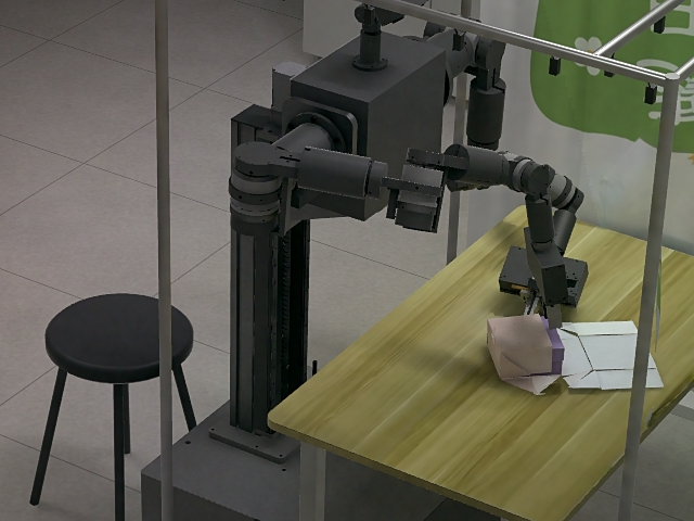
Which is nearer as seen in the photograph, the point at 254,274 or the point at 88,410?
the point at 254,274

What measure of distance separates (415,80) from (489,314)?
1.680 ft

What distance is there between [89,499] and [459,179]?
1.546 meters

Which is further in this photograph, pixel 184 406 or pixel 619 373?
pixel 184 406

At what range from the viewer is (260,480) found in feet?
15.750

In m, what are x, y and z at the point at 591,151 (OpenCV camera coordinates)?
(0.509, -0.227, 4.872)

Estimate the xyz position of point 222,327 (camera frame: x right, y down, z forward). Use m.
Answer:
(-0.315, 0.169, 5.939)

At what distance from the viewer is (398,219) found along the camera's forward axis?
4.074 meters

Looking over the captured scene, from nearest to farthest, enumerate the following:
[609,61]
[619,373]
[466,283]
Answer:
[609,61] < [619,373] < [466,283]

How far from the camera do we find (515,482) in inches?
161.88

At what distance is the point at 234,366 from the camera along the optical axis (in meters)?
4.866

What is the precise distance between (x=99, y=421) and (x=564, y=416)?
160.2 centimetres

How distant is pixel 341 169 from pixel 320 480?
2.066ft

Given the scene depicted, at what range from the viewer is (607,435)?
424.6 centimetres

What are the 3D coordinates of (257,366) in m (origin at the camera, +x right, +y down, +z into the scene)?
(-0.183, 0.216, 4.788)

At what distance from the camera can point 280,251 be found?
15.538 ft

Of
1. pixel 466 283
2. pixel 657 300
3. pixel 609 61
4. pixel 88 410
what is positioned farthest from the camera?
pixel 88 410

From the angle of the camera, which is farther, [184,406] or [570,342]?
[184,406]

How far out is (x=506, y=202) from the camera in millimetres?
5056

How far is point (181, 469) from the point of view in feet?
15.834

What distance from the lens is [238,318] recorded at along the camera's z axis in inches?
189.69

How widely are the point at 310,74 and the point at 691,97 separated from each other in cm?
83.9

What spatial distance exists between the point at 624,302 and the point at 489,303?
10.61 inches
